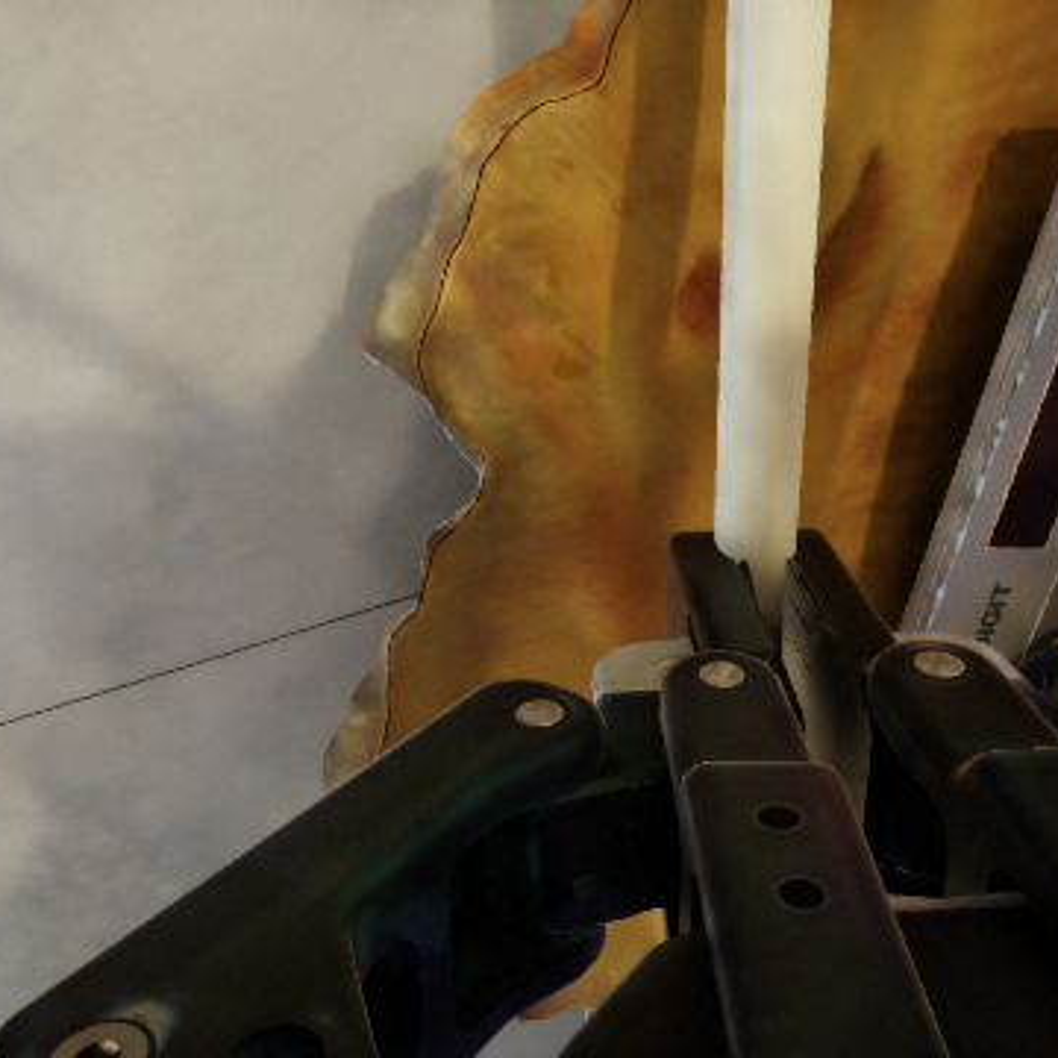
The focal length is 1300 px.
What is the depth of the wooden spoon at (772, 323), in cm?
14.4
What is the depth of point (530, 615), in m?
0.205
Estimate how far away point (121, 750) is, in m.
0.257
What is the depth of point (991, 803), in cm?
9.9
